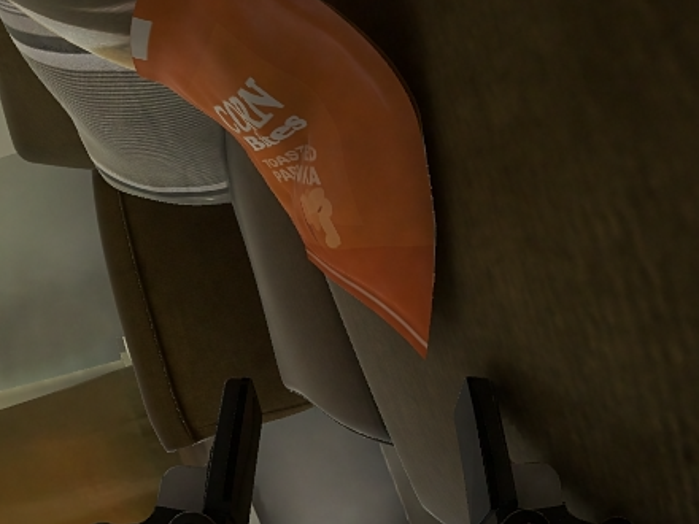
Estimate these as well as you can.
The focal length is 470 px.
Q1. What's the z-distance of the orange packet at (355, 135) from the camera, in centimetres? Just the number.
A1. 12.2

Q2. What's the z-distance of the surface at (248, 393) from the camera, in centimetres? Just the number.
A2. 11.4

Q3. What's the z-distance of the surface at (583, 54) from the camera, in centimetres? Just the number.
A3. 6.0

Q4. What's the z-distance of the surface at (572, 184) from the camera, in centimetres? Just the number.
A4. 7.2

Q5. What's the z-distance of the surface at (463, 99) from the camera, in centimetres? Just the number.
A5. 9.3

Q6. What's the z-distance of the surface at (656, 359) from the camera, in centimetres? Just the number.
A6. 6.5

